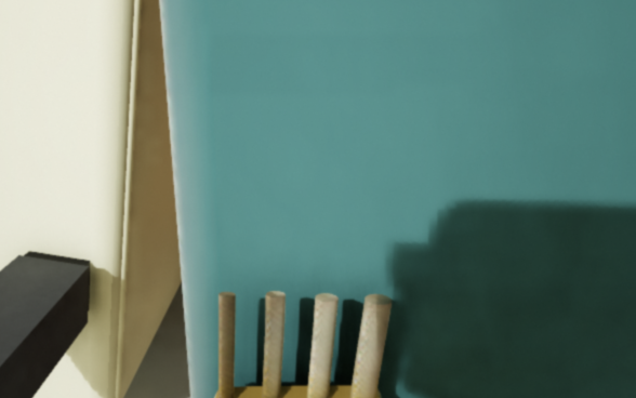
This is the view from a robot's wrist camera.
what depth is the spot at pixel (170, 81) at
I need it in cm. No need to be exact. 8
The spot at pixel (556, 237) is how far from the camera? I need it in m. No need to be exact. 0.08
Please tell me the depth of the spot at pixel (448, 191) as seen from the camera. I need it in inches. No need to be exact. 3
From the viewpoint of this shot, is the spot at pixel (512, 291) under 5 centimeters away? Nope.
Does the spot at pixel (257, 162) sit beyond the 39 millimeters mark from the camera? Yep.
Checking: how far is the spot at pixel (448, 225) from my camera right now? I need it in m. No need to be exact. 0.08
